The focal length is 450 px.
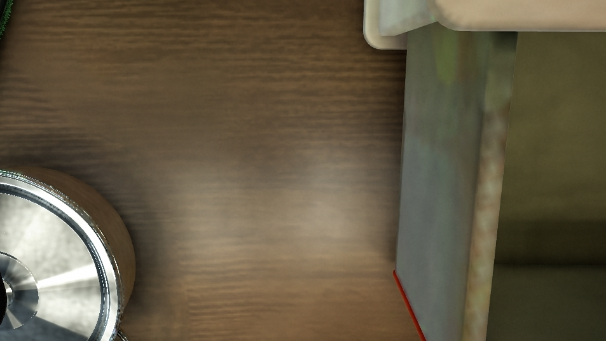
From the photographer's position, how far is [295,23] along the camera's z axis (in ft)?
0.627

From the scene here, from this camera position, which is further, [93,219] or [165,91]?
[165,91]

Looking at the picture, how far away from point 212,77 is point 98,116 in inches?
2.14

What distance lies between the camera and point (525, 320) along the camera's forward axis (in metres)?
0.155

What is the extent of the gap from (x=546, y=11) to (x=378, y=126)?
11.4 centimetres

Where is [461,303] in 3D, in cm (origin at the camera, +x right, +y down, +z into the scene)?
(4.1, 3.5, 11.9)

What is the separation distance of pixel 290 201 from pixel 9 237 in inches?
4.52

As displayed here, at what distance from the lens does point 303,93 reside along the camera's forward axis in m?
0.198

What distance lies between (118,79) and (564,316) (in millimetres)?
197

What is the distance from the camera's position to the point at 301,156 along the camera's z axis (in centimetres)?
20.4

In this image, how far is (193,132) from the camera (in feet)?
0.660

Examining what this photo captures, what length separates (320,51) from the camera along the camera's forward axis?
0.194 metres

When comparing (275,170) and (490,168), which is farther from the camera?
(275,170)

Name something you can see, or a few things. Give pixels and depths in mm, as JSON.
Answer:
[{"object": "pot", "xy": [88, 206], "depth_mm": 188}]

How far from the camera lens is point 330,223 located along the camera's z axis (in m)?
0.211

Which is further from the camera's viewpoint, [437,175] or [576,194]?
[576,194]

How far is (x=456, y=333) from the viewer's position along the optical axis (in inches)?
4.83

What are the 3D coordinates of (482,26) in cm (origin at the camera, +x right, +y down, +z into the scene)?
(3.5, -2.8, 9.0)
